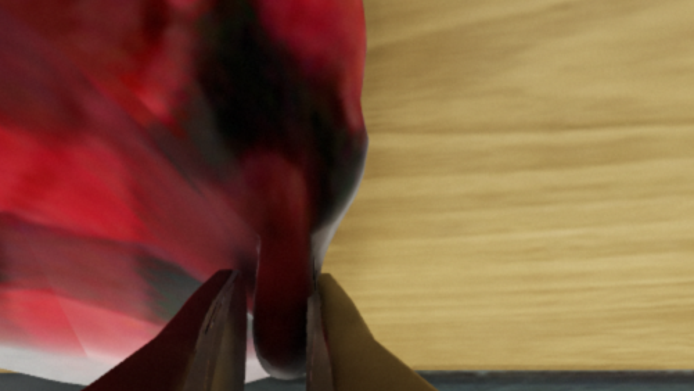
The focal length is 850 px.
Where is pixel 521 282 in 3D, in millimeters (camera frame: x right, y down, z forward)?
(40, 20, 196)

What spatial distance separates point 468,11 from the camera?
0.136 meters

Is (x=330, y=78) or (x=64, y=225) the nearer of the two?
(x=330, y=78)

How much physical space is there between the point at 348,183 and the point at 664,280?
0.311 ft

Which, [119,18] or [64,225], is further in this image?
[64,225]

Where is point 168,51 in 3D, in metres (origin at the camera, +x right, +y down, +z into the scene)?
(-0.026, -0.021, 0.125)

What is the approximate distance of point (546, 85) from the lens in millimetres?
147

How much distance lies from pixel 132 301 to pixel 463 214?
0.080 metres

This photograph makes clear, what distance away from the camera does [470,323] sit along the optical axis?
21.4 cm

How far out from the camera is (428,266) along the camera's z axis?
0.195 meters

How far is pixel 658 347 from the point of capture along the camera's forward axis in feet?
0.700

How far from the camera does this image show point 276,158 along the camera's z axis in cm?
12.8

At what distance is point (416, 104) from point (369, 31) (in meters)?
0.019

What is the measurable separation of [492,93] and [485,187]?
0.087 ft

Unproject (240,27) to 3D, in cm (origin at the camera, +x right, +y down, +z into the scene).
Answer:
(-1.5, -2.4, 11.9)

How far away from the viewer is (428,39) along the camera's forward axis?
141mm

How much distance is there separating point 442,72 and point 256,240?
0.044m

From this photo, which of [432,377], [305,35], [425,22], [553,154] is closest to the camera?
[305,35]

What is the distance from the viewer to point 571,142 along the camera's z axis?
0.516 feet

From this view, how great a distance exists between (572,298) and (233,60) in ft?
0.369

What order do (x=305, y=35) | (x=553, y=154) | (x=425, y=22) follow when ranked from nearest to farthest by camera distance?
(x=305, y=35), (x=425, y=22), (x=553, y=154)

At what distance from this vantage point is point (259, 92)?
0.407 ft
